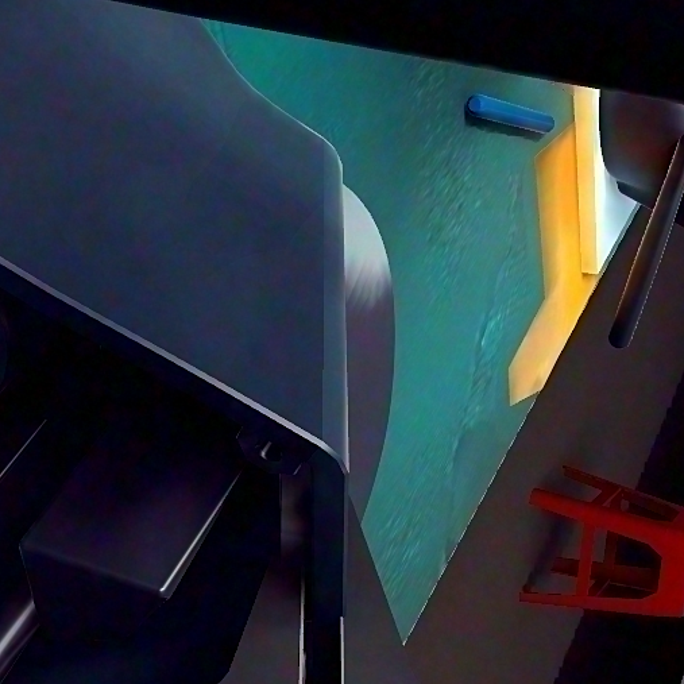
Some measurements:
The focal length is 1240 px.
Q1. Align with the blue pen: left or right? Format: JSON
A1. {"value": "right"}

Q2. If the hand keeps moving straight where it points, how far until the fingertips are level with the blue pen (mm)? Format: JSON
A2. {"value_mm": 352}

